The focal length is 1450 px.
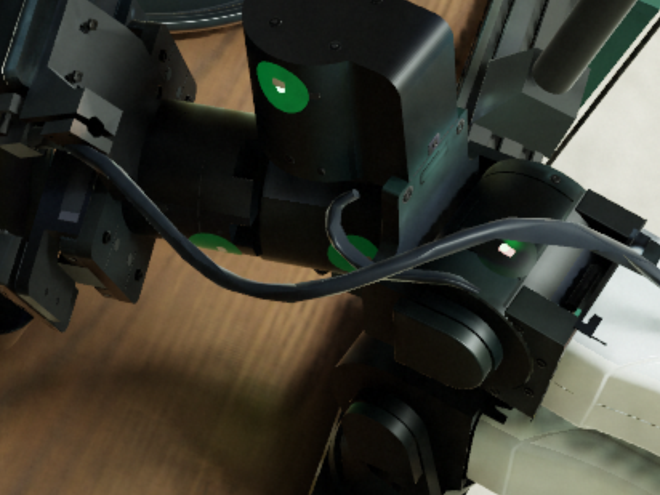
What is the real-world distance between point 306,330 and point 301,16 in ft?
1.006

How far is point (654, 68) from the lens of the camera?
190.5cm

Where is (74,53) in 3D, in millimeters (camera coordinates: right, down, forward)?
(-91, -69, 514)

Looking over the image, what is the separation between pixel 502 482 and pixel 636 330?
0.394 ft

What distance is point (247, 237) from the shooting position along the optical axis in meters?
0.565

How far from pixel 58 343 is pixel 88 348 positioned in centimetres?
1.6

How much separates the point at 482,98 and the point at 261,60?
0.372 metres

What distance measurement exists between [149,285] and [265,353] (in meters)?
0.070

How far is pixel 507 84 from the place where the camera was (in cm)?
83.2

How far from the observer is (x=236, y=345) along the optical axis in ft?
2.489

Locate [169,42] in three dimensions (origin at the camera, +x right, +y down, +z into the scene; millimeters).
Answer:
(-65, -83, 585)

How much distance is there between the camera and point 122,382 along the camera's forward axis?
733 millimetres

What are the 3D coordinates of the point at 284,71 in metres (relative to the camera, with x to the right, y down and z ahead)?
(-0.015, -0.059, 0.482)

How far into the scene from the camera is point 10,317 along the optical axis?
2.377ft

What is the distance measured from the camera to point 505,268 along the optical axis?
0.509 metres

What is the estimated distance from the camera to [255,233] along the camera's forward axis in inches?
22.27

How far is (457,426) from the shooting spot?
57.8cm
